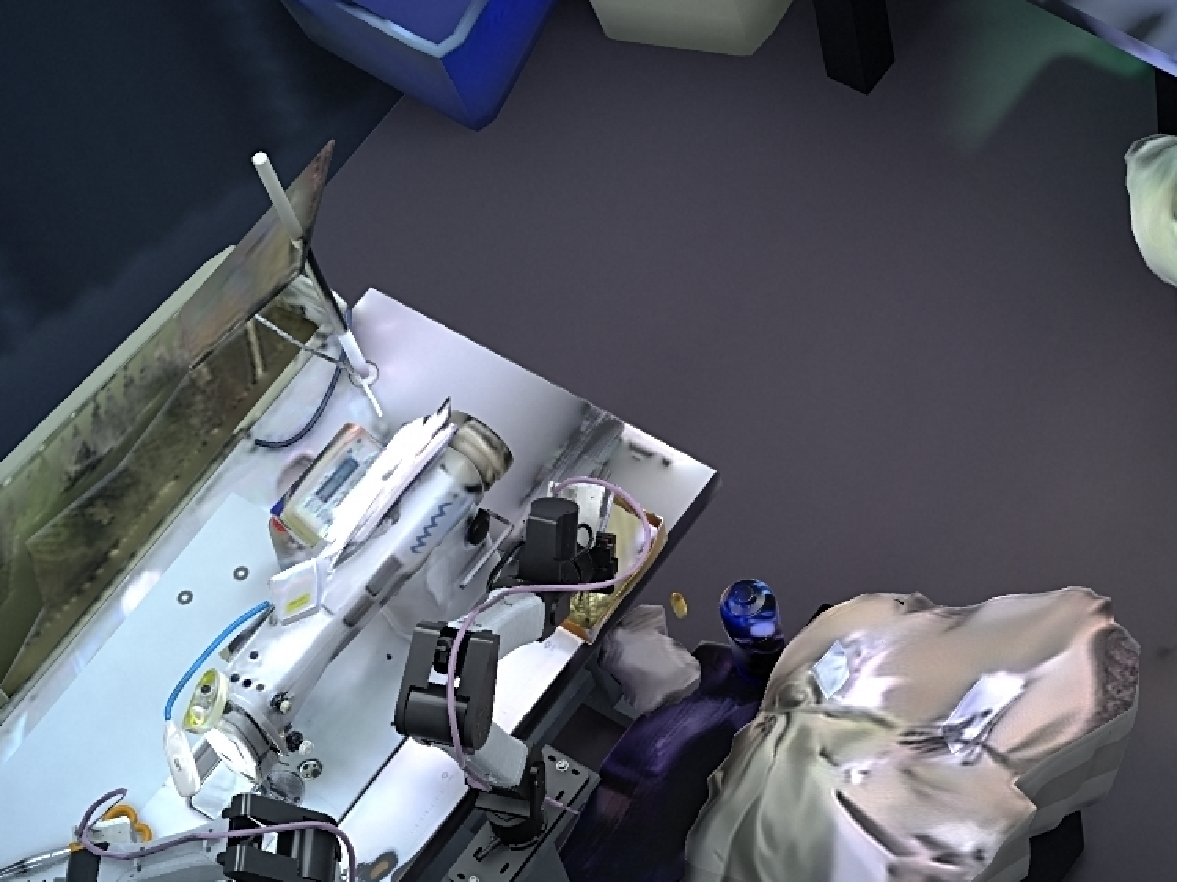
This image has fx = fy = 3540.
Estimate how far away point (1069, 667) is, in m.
4.401
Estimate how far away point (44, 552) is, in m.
4.570
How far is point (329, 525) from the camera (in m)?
4.166
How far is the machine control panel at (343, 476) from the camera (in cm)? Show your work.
Actual size: about 15.4 cm
Edges: (292, 537), (376, 438)
Size in the image = sqrt((376 - 292)^2 + (537 - 438)^2) = 130 px
Depth = focal length * actual size / size in the image = 3540 * 15.4 / 130 = 419.4 cm
